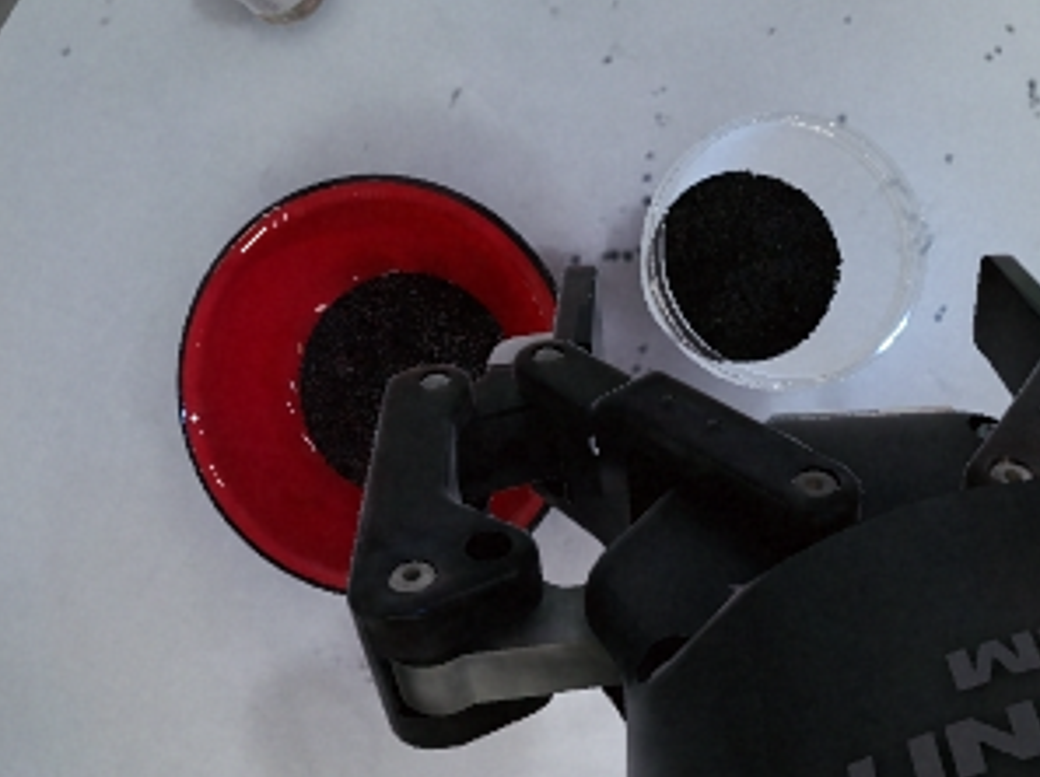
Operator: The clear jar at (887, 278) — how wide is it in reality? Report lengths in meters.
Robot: To fit around the clear jar at (887, 278), the fingers should spread 0.063 metres.
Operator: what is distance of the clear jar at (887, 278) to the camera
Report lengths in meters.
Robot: In this image, the depth of the clear jar at (887, 278) is roughly 0.225 metres.
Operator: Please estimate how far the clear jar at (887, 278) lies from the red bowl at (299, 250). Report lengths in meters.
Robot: The vector from the clear jar at (887, 278) to the red bowl at (299, 250) has a length of 0.226 metres.
